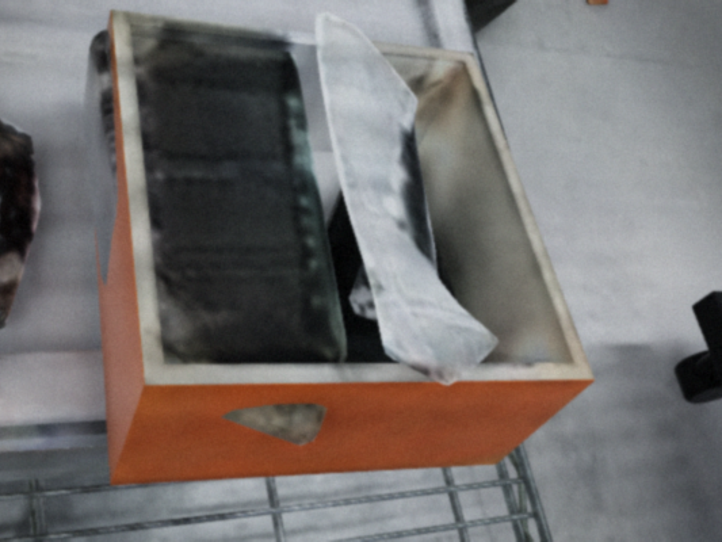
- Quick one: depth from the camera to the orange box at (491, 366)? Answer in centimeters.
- Approximately 28.1 centimeters.
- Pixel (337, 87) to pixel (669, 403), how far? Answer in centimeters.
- Approximately 61.2 centimeters.
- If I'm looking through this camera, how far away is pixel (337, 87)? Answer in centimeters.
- Approximately 30.8 centimeters.
